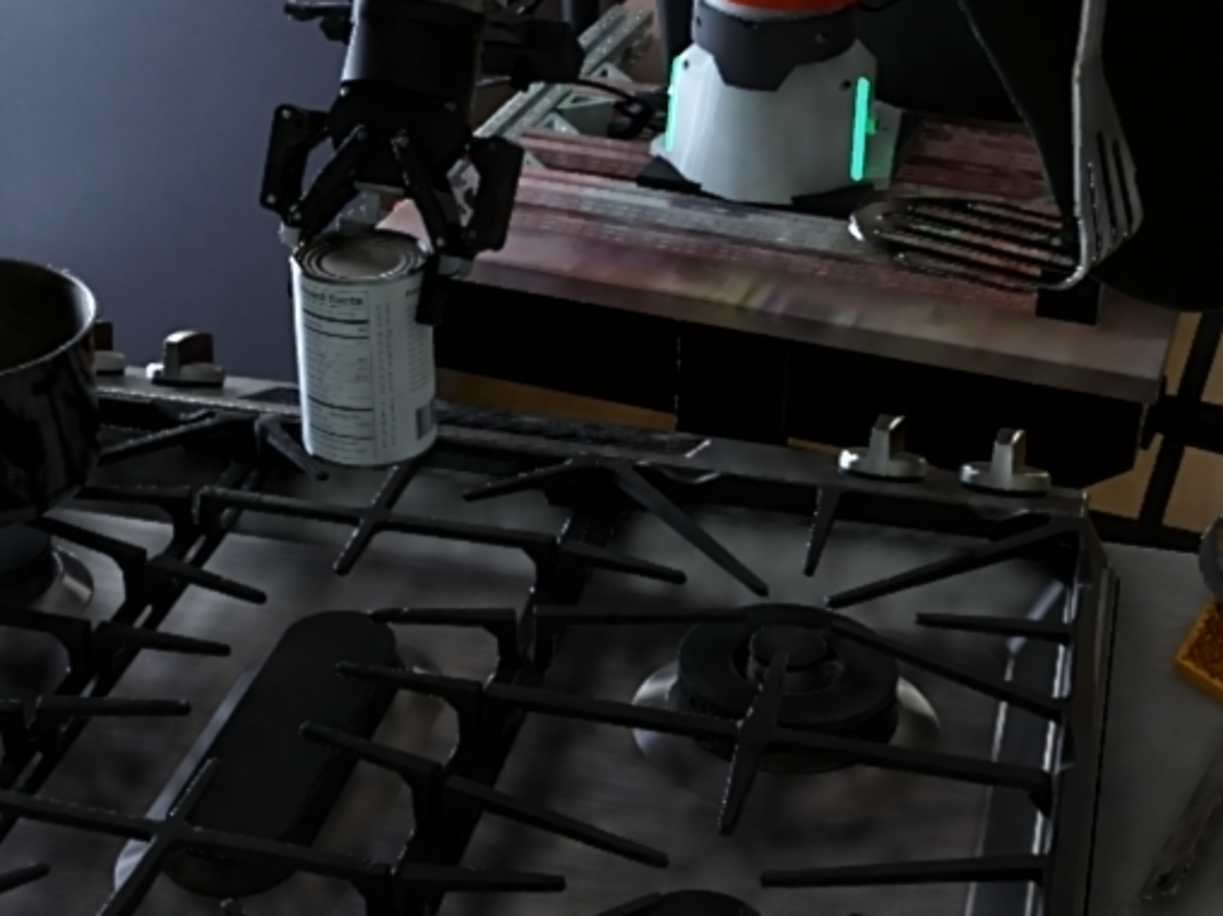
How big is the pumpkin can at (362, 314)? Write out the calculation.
Actual size ≈ 13.2 cm
Edge pixels: (359, 228), (369, 468)
Apparent size = √((369 - 359)² + (468 - 228)²) = 240 px
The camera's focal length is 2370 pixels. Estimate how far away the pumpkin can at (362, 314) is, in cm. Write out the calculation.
Depth = focal length · actual size / apparent size = 2370 · 13.2 / 240 = 130.3 cm
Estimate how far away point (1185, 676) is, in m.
1.236
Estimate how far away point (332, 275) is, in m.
1.263
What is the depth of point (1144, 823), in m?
1.131
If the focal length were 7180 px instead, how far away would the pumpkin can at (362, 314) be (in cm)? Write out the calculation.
Depth = focal length · actual size / apparent size = 7180 · 13.2 / 240 = 394.9 cm
